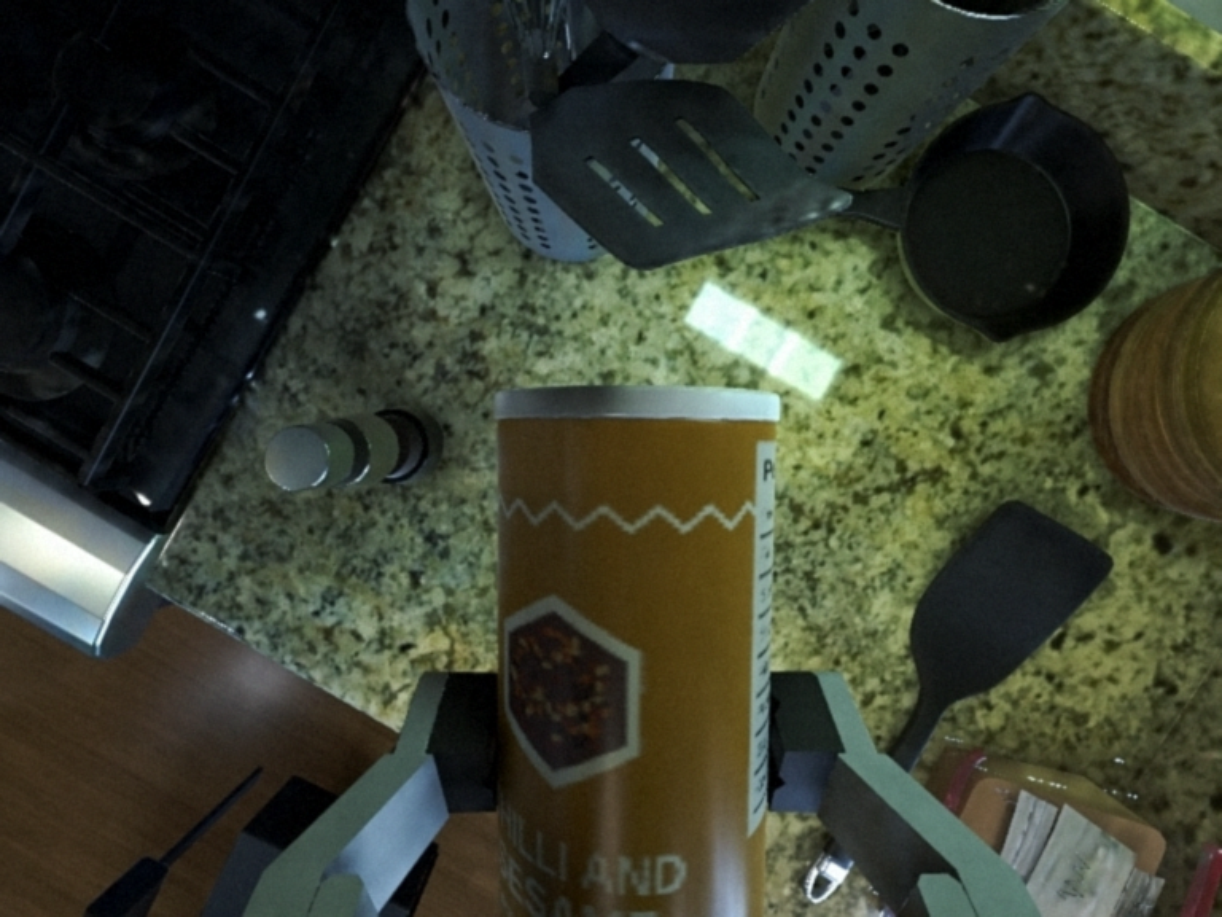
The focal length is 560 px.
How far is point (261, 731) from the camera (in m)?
1.353
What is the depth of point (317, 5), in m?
0.410
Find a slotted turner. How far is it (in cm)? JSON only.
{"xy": [788, 209], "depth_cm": 16.4}
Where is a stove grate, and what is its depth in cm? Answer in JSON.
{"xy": [62, 120], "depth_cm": 37.0}
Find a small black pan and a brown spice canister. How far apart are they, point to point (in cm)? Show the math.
Small black pan: pixel (965, 212), depth ≈ 41.2 cm
Brown spice canister: pixel (613, 569), depth ≈ 7.7 cm
Offset in the image plane ≈ 32.7 cm
Depth offset = 41.2 - 7.7 = 33.5 cm
Straight-line distance = sqrt(offset in the image plane^2 + depth offset^2) = sqrt(32.7^2 + 33.5^2) = 46.8 cm
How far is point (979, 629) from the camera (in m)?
0.424
